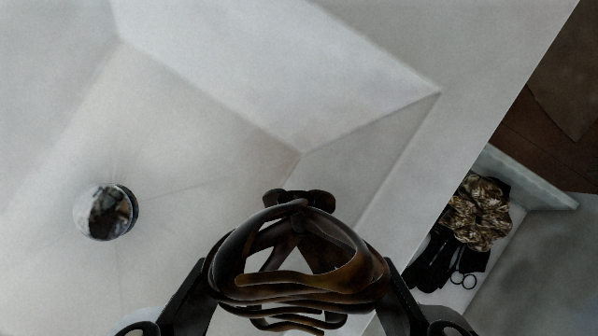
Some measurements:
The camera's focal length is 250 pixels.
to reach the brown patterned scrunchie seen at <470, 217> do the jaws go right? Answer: Yes.
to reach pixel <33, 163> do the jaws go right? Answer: No.
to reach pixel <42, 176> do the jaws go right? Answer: No.
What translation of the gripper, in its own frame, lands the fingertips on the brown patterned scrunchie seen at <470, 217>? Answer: You'd move 28.1 cm right, 9.2 cm down and 27.9 cm forward.
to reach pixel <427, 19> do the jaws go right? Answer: Yes.
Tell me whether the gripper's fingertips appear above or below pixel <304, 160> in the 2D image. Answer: The gripper's fingertips appear below pixel <304, 160> in the 2D image.
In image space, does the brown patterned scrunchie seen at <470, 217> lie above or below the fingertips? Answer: In the camera image, the brown patterned scrunchie seen at <470, 217> is above the fingertips.
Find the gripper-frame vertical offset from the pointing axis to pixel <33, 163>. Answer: Pixel <33, 163> is 1.6 cm up.
